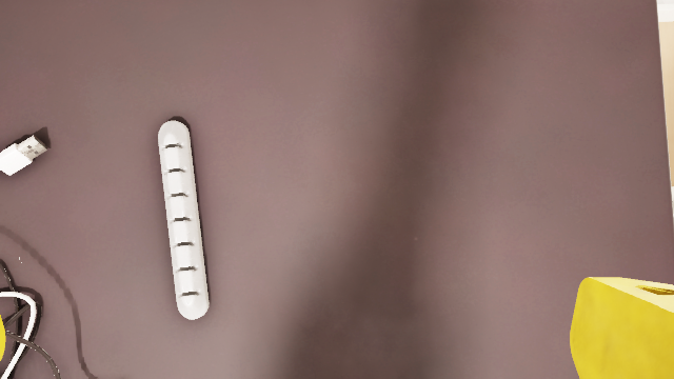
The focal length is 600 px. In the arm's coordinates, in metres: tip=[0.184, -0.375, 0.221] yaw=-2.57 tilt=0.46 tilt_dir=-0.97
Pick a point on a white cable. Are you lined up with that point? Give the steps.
White cable: at (10, 161)
Spot straight below the gripper: (329, 238)
Error right in the image ≈ -0.198 m
Error up in the image ≈ 0.048 m
Image right, in the arm's axes = (cos(yaw), sin(yaw)) = (cos(-2.57), sin(-2.57)) = (-0.841, -0.541)
Image up, in the arm's axes = (-sin(yaw), cos(yaw)) = (0.541, -0.841)
Move = error right * image right + error up * image up = -0.198 * (-0.841, -0.541) + 0.048 * (0.541, -0.841) = (0.192, 0.067) m
Target = tip + move = (0.184, -0.375) + (0.192, 0.067) = (0.376, -0.308) m
Distance to move = sqrt(0.192^2 + 0.067^2) = 0.203 m
Lined up (within 0.02 m)? 0.203 >= 0.02, so no
